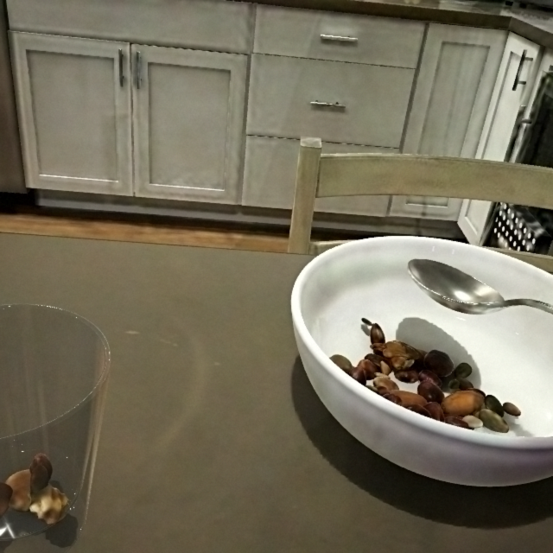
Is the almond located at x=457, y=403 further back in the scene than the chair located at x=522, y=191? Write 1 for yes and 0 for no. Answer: 0
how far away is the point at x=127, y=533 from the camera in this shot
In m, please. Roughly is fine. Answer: 0.26 meters.
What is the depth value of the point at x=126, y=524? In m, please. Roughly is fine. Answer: 0.26 meters.
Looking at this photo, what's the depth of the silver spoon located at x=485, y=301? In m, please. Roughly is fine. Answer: 0.29 meters.
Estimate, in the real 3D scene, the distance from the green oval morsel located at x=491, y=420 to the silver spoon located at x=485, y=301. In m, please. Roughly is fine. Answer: 0.06 meters.
